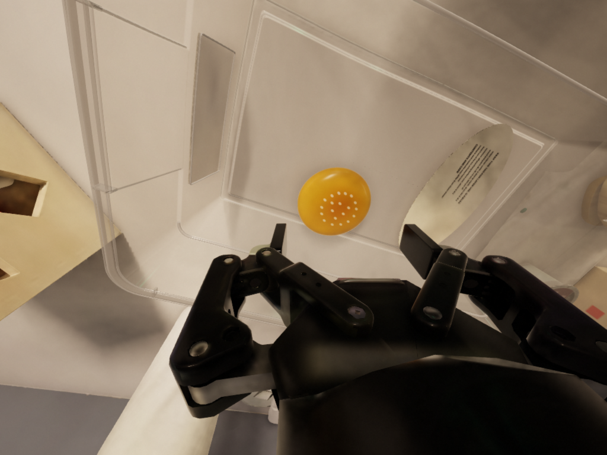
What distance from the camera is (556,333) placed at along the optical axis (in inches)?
2.86

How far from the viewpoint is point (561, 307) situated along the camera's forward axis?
0.08m

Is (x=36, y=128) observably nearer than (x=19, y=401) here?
Yes

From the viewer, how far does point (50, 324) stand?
0.32m

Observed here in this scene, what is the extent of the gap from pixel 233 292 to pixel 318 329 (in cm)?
5.3

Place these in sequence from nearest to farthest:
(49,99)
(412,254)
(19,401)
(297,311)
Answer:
(297,311)
(412,254)
(49,99)
(19,401)

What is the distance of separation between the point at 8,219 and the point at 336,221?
25.8 cm

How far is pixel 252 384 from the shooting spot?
0.07 m

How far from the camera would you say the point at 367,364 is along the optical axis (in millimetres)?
62

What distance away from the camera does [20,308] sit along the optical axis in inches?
11.84

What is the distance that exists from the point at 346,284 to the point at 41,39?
27.4cm

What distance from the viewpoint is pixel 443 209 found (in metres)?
0.22

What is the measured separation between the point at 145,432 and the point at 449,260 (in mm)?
265

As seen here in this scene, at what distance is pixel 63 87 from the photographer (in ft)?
0.57

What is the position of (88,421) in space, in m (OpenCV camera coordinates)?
(-0.395, 0.357, 0.395)

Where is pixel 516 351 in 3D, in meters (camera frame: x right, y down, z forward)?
(0.067, 0.039, 0.068)

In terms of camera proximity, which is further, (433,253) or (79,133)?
(79,133)

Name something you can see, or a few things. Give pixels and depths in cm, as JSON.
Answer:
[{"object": "toy burger bun", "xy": [334, 206], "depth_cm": 20.2}]
